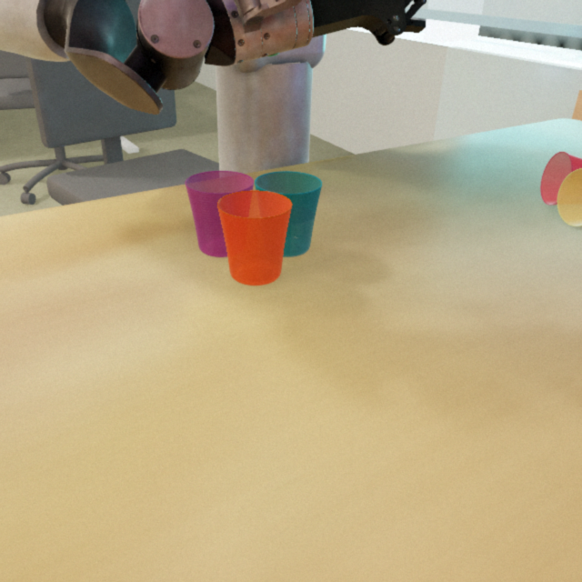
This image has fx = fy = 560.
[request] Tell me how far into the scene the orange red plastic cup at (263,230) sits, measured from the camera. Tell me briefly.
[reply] Close to 530mm.
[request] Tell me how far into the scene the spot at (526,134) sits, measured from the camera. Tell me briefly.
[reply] 1143mm or so.
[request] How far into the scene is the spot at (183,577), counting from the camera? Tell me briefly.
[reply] Close to 299mm.
